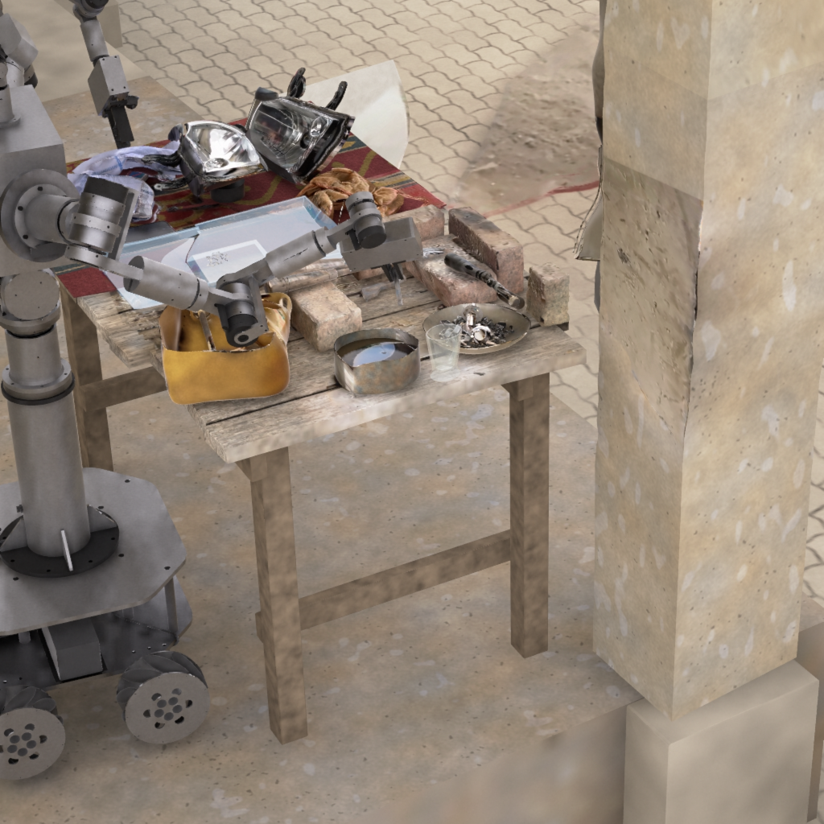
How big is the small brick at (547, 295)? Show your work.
Physical span: about 12.5 cm
Edges: (547, 262), (547, 325)
Span in the image = 325 - 262 = 63 px
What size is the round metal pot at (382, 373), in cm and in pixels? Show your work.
Physical span: about 16.3 cm
Edges: (334, 364), (419, 358)
Span in the image = sqrt((419 - 334)^2 + (364 - 358)^2) = 85 px
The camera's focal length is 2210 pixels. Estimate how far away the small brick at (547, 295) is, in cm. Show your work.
Depth = focal length * physical span / span in the image = 2210 * 12.5 / 63 = 438.5 cm
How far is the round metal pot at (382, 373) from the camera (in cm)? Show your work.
Depth = focal length * physical span / span in the image = 2210 * 16.3 / 85 = 423.8 cm
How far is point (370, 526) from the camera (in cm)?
516.2
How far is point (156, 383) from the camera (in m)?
5.26
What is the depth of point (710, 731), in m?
4.53
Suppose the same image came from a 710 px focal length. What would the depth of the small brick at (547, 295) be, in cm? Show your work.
Depth = focal length * physical span / span in the image = 710 * 12.5 / 63 = 140.9 cm
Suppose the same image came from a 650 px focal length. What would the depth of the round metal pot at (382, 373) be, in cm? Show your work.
Depth = focal length * physical span / span in the image = 650 * 16.3 / 85 = 124.6 cm
